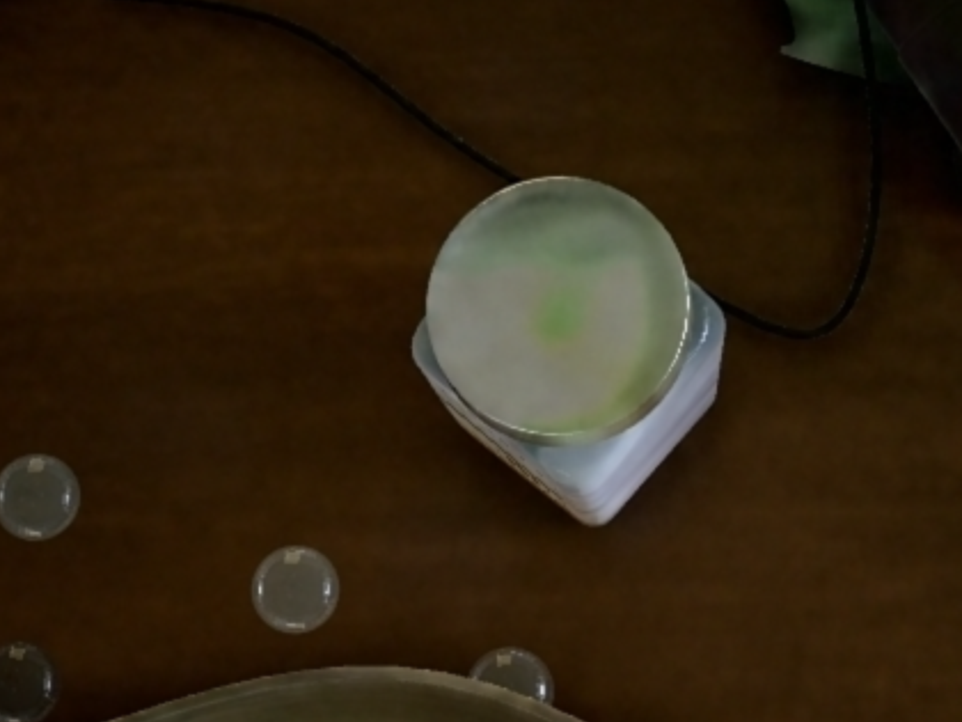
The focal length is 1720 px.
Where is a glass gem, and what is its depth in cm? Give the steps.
Location: (46, 482)
Edges: (4, 529), (68, 465)
Size in the image = sqrt((68 - 4)**2 + (529 - 465)**2) = 91 px
True size ~ 1.9 cm
Depth = focal length * true size / size in the image = 1720 * 1.9 / 91 = 35.9 cm
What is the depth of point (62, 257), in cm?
38.8
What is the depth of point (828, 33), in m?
0.36
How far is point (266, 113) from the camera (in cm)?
39.0
